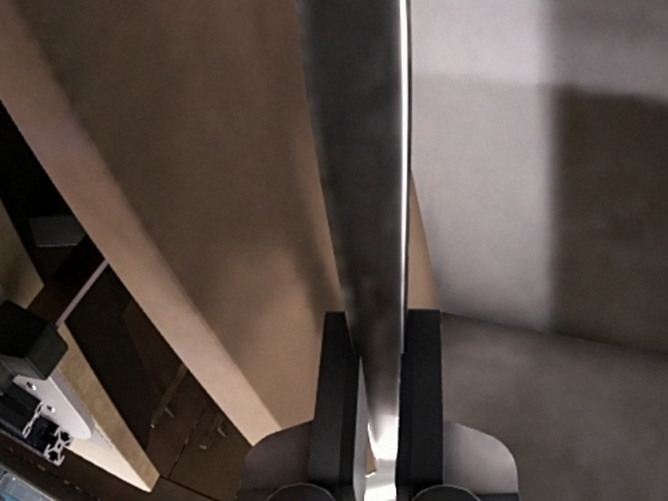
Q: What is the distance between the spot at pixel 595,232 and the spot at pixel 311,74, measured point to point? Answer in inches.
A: About 5 in, straight-line.
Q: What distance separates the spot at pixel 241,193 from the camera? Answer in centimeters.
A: Roughly 12 cm.
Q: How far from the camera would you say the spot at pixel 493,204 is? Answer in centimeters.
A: About 20 cm from the camera.
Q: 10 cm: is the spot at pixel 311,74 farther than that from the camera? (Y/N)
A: N
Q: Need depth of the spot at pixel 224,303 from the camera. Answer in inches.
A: The depth is 5 in.
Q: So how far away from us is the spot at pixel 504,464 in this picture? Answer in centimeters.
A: The spot at pixel 504,464 sits about 10 cm away.
